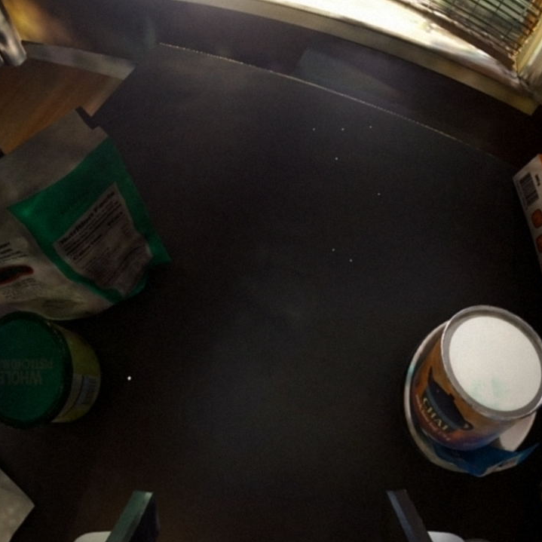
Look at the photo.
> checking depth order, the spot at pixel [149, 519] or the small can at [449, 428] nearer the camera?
the spot at pixel [149, 519]
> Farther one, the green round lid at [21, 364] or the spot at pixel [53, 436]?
the spot at pixel [53, 436]
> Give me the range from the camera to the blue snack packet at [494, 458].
215 millimetres
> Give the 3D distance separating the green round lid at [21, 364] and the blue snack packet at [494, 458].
340 millimetres
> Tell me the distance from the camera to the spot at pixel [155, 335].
310 millimetres
